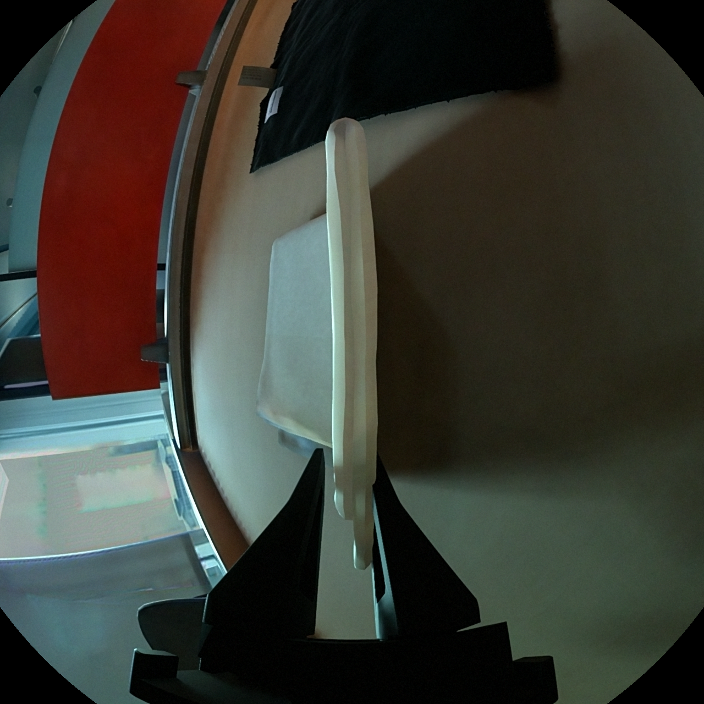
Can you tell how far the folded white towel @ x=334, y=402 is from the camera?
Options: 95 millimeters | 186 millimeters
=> 95 millimeters
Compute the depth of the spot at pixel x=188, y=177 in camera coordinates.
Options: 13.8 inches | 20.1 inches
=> 20.1 inches
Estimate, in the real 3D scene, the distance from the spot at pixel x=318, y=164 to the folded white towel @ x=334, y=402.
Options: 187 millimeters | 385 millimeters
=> 187 millimeters
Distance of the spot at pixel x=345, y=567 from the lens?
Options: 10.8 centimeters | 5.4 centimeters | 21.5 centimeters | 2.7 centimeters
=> 21.5 centimeters
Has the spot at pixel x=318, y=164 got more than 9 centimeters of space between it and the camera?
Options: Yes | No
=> Yes
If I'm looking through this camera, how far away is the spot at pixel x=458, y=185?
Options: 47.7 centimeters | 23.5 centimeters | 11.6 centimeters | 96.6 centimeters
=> 11.6 centimeters
